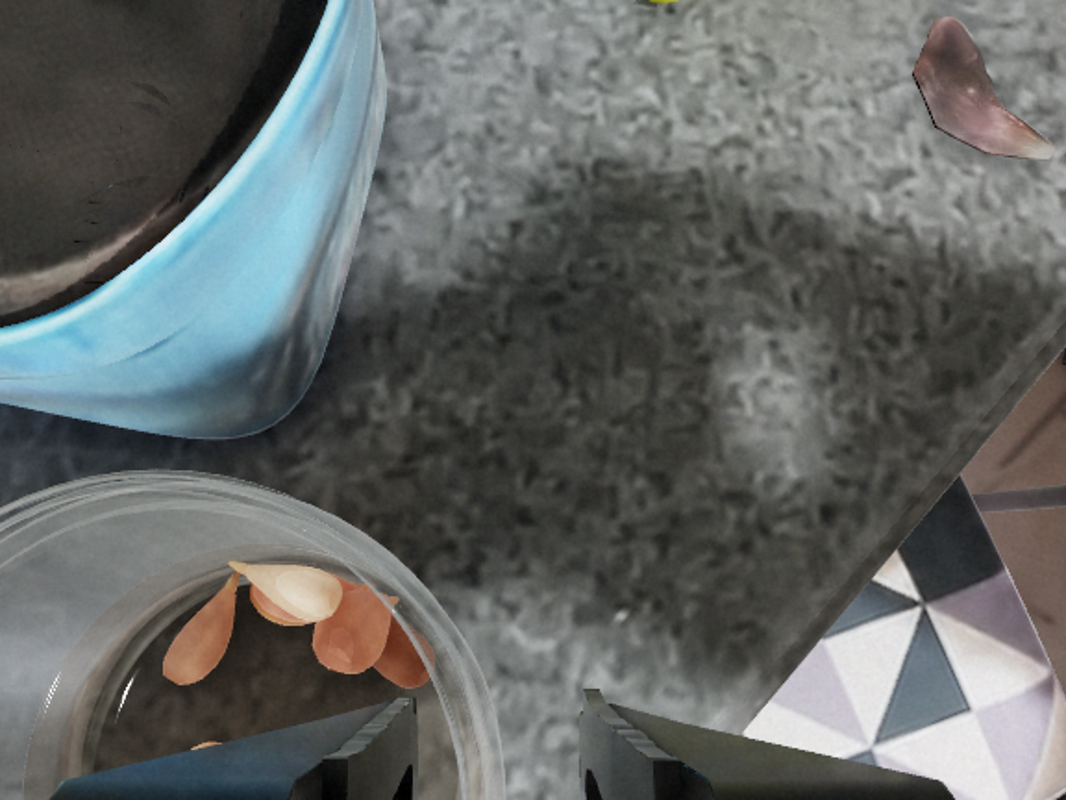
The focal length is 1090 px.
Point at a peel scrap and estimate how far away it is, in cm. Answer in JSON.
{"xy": [970, 123], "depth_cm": 30.2}
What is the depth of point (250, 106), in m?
0.244
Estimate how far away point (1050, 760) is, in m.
0.571
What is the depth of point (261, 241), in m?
0.206
